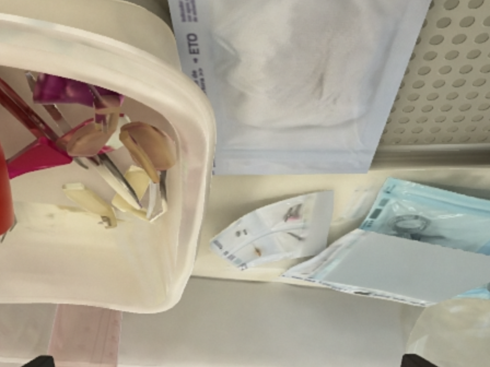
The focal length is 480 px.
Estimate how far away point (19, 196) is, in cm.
35.1
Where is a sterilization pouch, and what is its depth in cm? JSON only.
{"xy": [424, 279], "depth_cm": 46.0}
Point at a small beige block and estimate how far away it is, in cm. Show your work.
Location: (133, 178)
Edge pixels: (130, 166), (145, 190)
Size in pixels = sqrt((145 - 130)^2 + (190 - 166)^2) = 28 px
Real size: about 1.9 cm
Depth = focal length * real size / size in pixels = 480 * 1.9 / 28 = 32.6 cm
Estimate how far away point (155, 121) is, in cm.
26.9
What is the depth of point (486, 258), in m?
0.392
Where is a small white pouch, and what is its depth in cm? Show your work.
Location: (271, 223)
Edge pixels: (210, 245), (331, 220)
Size in pixels = sqrt((331 - 210)^2 + (245 - 220)^2) = 124 px
Real size: about 10.3 cm
Depth = focal length * real size / size in pixels = 480 * 10.3 / 124 = 39.9 cm
